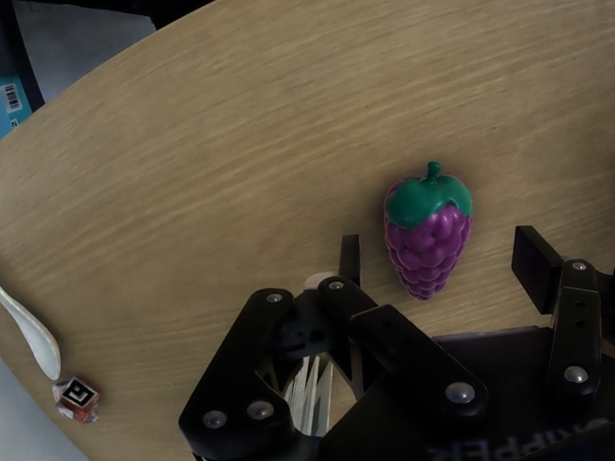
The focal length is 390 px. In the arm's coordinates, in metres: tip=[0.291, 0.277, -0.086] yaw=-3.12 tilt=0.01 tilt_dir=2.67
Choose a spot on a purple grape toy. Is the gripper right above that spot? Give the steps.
Purple grape toy: at (427, 262)
Going straight down, the gripper lands at: (434, 238)
Error right in the picture ≈ -0.002 m
Error up in the picture ≈ -0.013 m
Picture right, in the arm's axes = (cos(yaw), sin(yaw)) = (cos(-3.12), sin(-3.12)) = (-1.000, -0.022)
Picture up, in the arm's axes = (-sin(yaw), cos(yaw)) = (0.022, -1.000)
Move = error right × picture right + error up × picture up = -0.002 × (-1.000, -0.022) + (-0.013) × (0.022, -1.000) = (0.002, 0.013) m
Target = tip + move = (0.291, 0.277) + (0.002, 0.013) = (0.293, 0.290) m
Length of the move = √(0.002² + 0.013²) = 0.013 m
Lined up (within 0.02 m)? 0.013 < 0.02, so yes
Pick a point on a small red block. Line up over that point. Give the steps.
Small red block: at (74, 404)
Going straight down, the gripper lands at: (434, 238)
Error right in the picture ≈ -0.285 m
Error up in the picture ≈ -0.158 m
Picture right, in the arm's axes = (cos(yaw), sin(yaw)) = (cos(-3.12), sin(-3.12)) = (-1.000, -0.022)
Picture up, in the arm's axes = (-sin(yaw), cos(yaw)) = (0.022, -1.000)
Move = error right × picture right + error up × picture up = -0.285 × (-1.000, -0.022) + (-0.158) × (0.022, -1.000) = (0.282, 0.164) m
Target = tip + move = (0.291, 0.277) + (0.282, 0.164) = (0.573, 0.441) m
Length of the move = √(0.282² + 0.164²) = 0.326 m
Lined up before moving (within 0.02 m)? 0.326 ≥ 0.02, so no
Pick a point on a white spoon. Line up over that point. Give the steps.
White spoon: at (37, 338)
Going straight down, the gripper lands at: (434, 238)
Error right in the picture ≈ -0.317 m
Error up in the picture ≈ -0.104 m
Picture right, in the arm's axes = (cos(yaw), sin(yaw)) = (cos(-3.12), sin(-3.12)) = (-1.000, -0.022)
Picture up, in the arm's axes = (-sin(yaw), cos(yaw)) = (0.022, -1.000)
Move = error right × picture right + error up × picture up = -0.317 × (-1.000, -0.022) + (-0.104) × (0.022, -1.000) = (0.315, 0.111) m
Target = tip + move = (0.291, 0.277) + (0.315, 0.111) = (0.606, 0.388) m
Length of the move = √(0.315² + 0.111²) = 0.334 m
Lined up before moving (within 0.02 m)? 0.334 ≥ 0.02, so no
